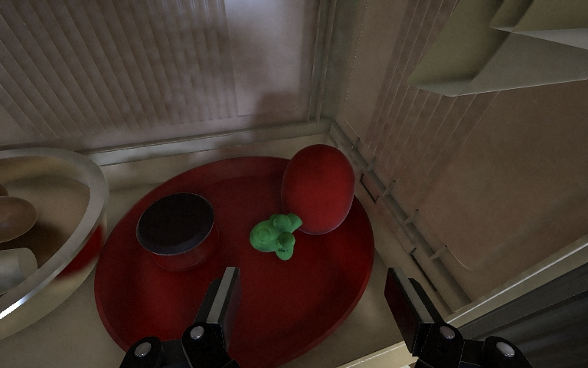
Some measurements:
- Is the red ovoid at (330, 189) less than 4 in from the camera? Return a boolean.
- false
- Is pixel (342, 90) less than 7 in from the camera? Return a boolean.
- false
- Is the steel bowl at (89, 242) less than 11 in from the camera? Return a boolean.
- true
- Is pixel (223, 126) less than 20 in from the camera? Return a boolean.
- true
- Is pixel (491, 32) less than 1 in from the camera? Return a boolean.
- true
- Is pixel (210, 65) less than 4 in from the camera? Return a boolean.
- false
